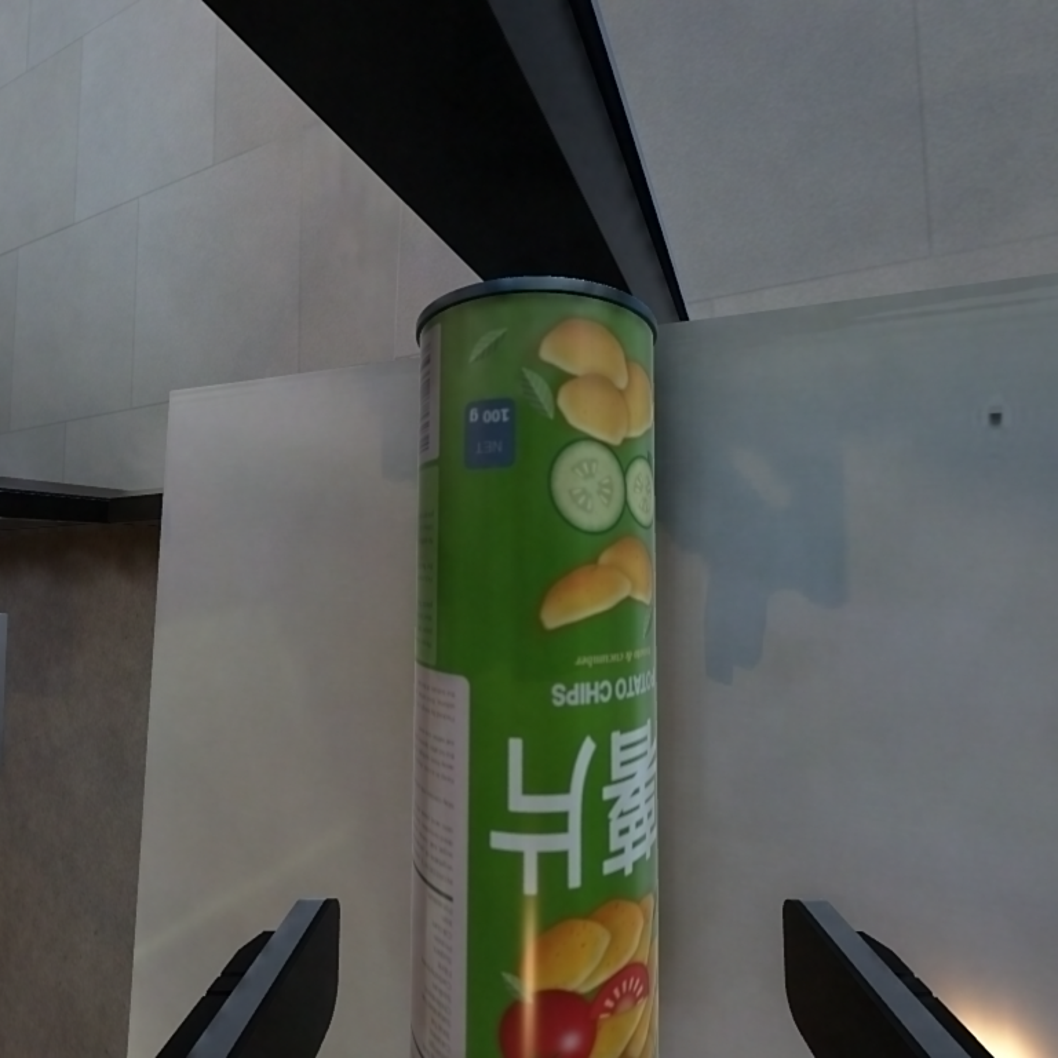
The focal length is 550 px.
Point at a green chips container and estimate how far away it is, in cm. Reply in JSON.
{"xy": [491, 911], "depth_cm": 12.1}
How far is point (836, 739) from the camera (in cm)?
15.6
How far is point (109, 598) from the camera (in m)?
1.475
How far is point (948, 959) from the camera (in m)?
0.143
